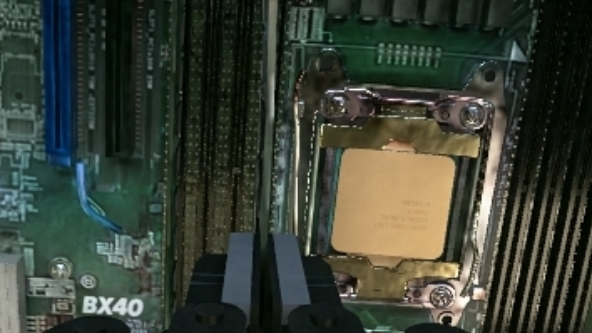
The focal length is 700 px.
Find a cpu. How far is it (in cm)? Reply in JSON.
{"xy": [388, 221], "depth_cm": 25.8}
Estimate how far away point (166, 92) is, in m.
0.25
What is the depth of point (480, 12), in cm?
23.7
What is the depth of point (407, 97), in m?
0.25
